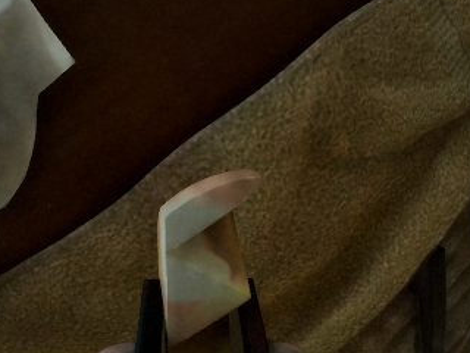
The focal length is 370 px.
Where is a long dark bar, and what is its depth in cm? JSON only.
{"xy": [431, 275], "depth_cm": 19.9}
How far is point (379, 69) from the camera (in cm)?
17.5
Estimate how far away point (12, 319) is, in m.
0.161
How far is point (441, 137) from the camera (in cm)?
18.8
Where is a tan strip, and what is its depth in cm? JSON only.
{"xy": [190, 280], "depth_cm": 9.6}
